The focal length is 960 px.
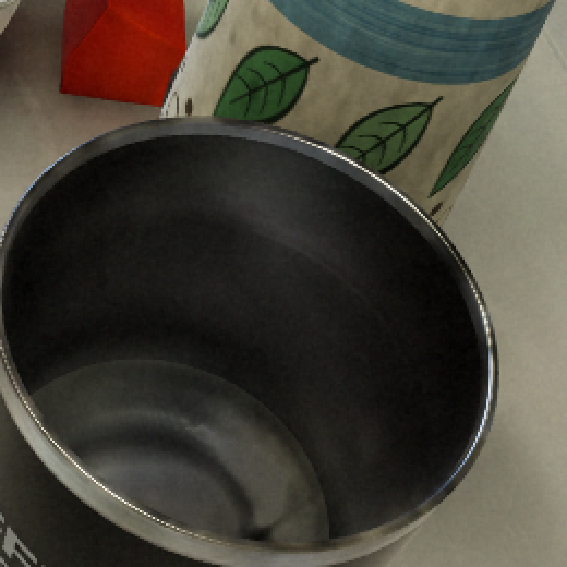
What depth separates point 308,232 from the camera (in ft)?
0.616

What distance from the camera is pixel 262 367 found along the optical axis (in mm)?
224

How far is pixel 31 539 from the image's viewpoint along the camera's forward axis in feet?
0.469

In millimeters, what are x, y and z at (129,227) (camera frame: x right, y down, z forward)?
(-29, -10, 184)

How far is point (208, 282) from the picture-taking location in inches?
8.07

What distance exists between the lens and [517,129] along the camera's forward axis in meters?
0.386

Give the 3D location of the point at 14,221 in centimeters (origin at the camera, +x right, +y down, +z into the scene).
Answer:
(-4.1, -0.9, 14.4)

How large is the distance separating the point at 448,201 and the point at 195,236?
7.5cm

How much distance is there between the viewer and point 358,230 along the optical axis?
0.181 metres

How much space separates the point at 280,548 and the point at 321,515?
97 millimetres

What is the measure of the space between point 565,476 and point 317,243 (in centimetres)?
14.7

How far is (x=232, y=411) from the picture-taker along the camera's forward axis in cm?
23.4

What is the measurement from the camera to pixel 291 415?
22.7 cm

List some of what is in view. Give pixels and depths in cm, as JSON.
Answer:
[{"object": "black tumbler", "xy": [129, 417], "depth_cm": 23.3}, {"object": "red block", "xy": [136, 44], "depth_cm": 31.5}]
